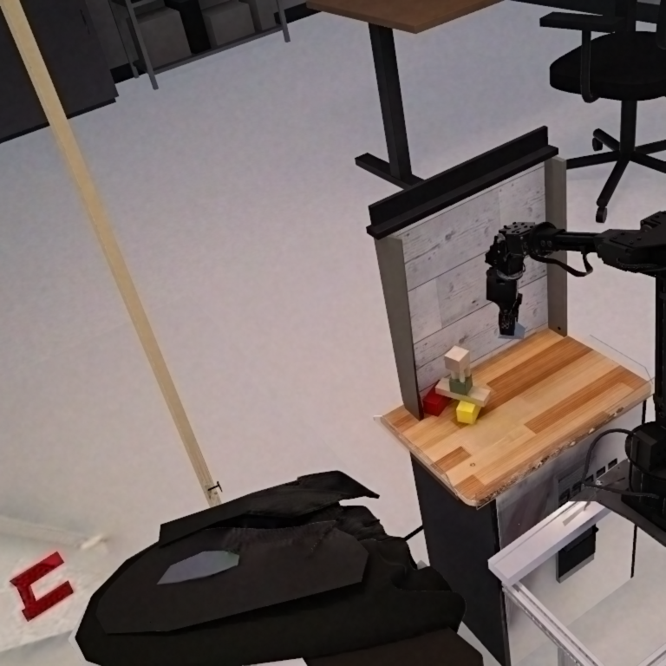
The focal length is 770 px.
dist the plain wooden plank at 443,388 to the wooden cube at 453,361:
0.3 feet
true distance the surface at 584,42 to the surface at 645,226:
5.7 feet
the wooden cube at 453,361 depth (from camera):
4.1 feet
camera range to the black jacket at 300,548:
3.7 feet
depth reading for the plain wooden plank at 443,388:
4.3 feet
